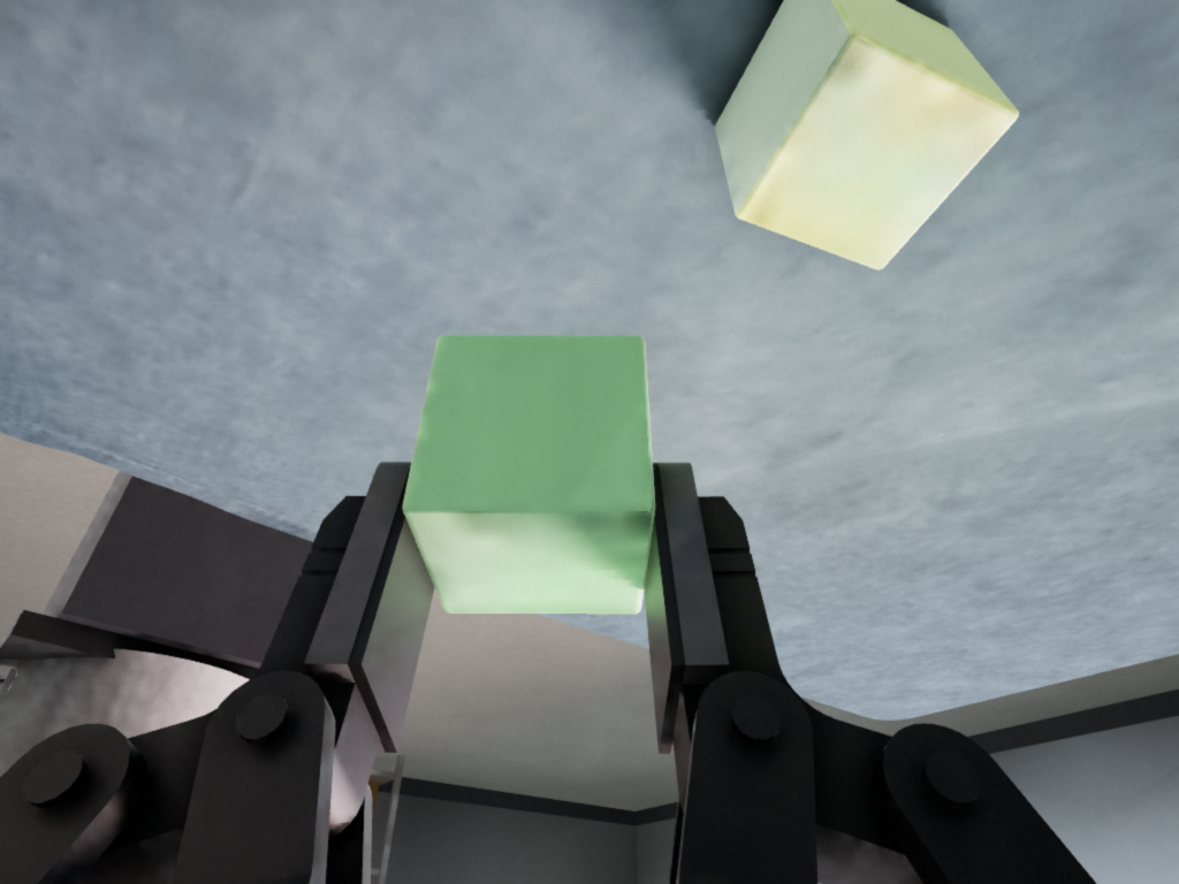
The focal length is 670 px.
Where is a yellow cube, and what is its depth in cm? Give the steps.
Location: (875, 131)
Endpoints: (800, 241), (924, 15)
Size in the image = √((924 - 800)² + (241 - 15)²) = 258 px
Physical size ≈ 4.6 cm
Distance = focal length · physical size / size in the image = 670 · 4.6 / 258 = 11.9 cm
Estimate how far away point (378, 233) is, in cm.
16.8
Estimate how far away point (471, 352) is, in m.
0.11
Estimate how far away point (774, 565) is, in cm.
30.7
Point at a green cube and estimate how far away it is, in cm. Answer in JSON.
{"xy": [508, 446], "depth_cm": 9.8}
